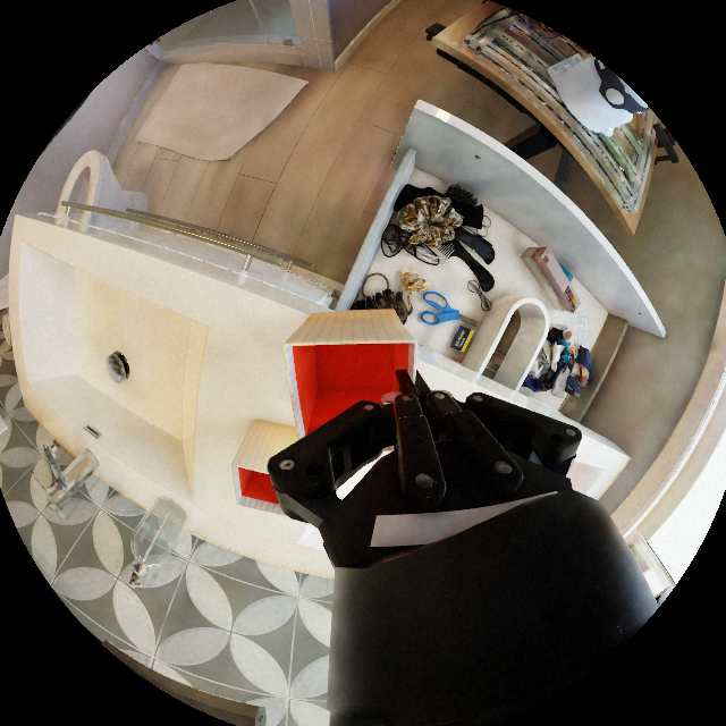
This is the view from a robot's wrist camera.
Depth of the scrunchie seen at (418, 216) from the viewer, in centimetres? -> 37.9 cm.
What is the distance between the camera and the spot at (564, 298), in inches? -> 17.3 in.
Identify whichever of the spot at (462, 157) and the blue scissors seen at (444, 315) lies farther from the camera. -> The blue scissors seen at (444, 315).
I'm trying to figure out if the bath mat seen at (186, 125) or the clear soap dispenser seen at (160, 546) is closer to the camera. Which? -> The clear soap dispenser.
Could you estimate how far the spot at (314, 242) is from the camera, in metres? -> 1.013 m.
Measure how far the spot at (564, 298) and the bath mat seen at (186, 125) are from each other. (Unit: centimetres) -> 170.1 cm.
